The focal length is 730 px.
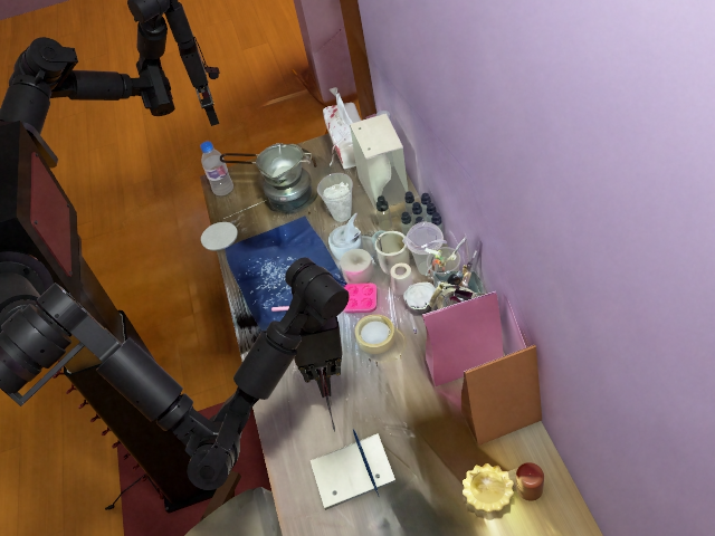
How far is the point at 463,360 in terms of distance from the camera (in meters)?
1.542

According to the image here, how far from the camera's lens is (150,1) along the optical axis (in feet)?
5.457

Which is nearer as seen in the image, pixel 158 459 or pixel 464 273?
pixel 464 273

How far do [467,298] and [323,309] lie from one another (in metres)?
0.524

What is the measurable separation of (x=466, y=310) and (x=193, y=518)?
49.55 inches

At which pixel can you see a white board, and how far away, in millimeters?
(346, 485), 1440 millimeters

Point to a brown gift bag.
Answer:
(507, 399)

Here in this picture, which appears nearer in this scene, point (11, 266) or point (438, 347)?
point (11, 266)

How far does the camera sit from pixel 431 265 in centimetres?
167.5

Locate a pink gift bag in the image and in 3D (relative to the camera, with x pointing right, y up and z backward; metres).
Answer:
(479, 344), at (0.257, -0.161, -1.529)

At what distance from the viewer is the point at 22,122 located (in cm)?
154.3

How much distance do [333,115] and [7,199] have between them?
102.2 centimetres

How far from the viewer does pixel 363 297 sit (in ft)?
5.732

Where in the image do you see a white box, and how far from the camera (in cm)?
(392,188), 191.6 cm

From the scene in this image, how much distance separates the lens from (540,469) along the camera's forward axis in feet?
4.417

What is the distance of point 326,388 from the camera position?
1.483 metres

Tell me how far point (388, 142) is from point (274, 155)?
338 millimetres

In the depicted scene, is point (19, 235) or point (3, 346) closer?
point (3, 346)

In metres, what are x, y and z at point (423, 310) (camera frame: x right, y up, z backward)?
(0.155, -0.100, -1.696)

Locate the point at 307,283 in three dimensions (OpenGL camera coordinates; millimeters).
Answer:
(-81, -25, -1184)

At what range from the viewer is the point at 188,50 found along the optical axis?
1799 mm
